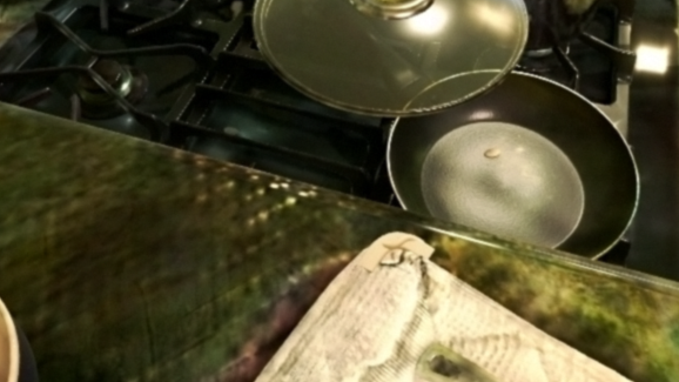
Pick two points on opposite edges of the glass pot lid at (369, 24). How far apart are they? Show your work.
Actual span ≈ 18.8 cm
Endpoints: (252, 24), (528, 24)
Apparent span = 528 − 252 = 276 px
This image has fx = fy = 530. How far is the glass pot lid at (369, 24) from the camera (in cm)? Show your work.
Distance = focal length × actual span / apparent span = 530 × 18.8 / 276 = 36.1 cm
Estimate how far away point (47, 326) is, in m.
0.281
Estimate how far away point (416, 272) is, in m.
0.288
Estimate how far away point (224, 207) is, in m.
0.324
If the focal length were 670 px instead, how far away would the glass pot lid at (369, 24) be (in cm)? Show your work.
Distance = focal length × actual span / apparent span = 670 × 18.8 / 276 = 45.6 cm
